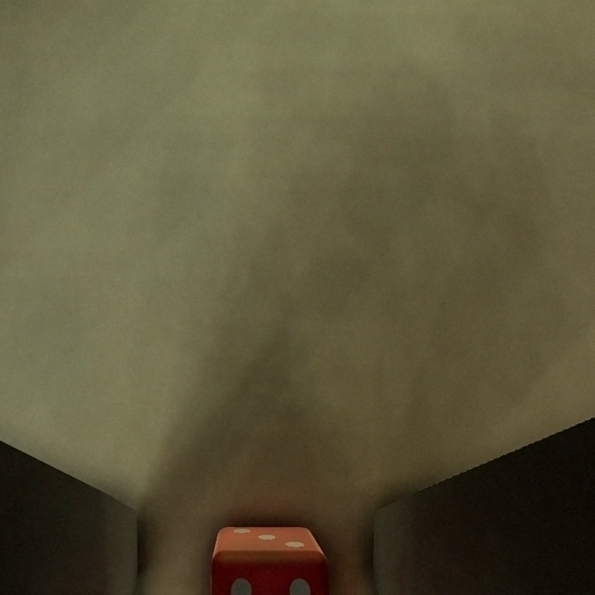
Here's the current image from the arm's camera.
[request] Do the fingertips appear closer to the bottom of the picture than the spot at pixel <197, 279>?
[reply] Yes.
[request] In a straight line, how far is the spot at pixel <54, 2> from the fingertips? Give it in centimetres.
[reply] Approximately 14.5 cm.
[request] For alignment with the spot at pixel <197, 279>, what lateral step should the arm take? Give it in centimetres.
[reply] 1.2 cm left.
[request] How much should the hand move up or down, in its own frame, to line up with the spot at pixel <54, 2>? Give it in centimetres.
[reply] 11.8 cm up.
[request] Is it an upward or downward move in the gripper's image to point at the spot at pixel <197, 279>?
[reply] Up.
